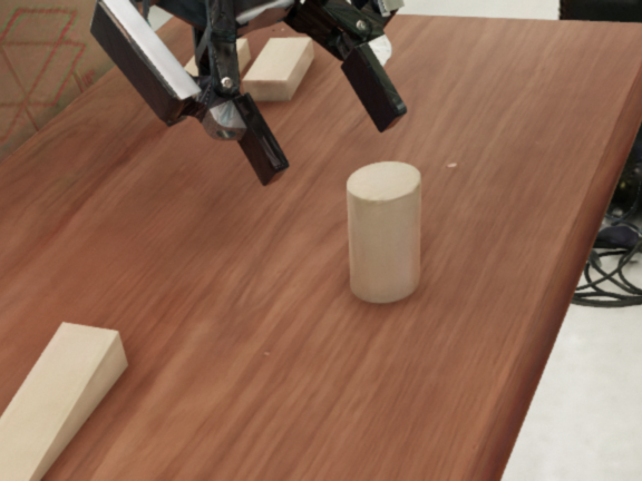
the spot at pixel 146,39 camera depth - 0.489 m
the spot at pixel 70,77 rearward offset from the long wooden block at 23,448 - 0.318 m
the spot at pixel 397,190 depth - 0.482 m
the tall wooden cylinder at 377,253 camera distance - 0.499 m
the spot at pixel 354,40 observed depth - 0.530 m
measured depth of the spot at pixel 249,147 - 0.509 m
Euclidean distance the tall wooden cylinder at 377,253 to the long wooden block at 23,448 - 0.166 m
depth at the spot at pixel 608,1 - 1.646 m
